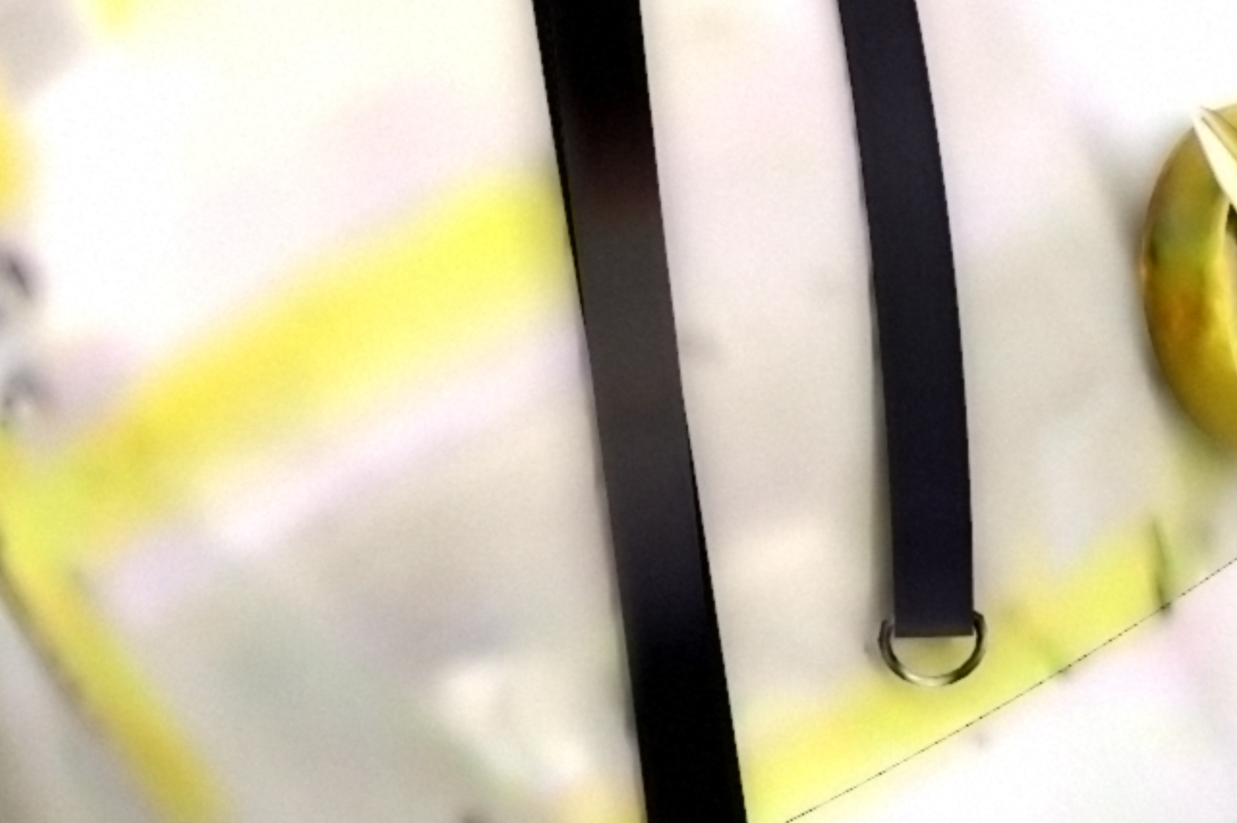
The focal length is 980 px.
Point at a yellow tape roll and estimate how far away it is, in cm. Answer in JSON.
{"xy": [1187, 356], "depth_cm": 18.4}
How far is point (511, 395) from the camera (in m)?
0.195
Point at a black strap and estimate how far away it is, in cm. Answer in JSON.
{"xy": [619, 107], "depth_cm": 17.3}
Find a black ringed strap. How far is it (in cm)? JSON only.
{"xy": [936, 431], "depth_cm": 19.2}
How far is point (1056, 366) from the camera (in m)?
0.198
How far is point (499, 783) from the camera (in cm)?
21.8
